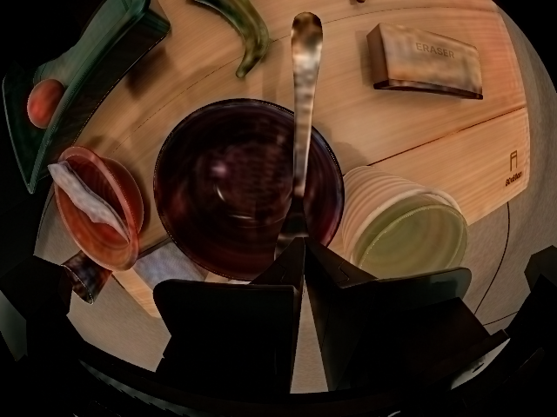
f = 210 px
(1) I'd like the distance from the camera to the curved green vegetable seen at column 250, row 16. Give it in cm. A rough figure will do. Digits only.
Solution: 12
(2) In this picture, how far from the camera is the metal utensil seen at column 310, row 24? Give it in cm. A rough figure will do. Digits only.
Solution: 9
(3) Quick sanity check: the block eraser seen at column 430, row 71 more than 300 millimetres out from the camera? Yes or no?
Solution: No
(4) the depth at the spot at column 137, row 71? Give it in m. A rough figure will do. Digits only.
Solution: 0.16
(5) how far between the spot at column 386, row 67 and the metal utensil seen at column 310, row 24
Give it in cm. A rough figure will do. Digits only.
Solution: 8
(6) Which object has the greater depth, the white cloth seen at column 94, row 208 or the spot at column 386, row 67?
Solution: white cloth seen at column 94, row 208
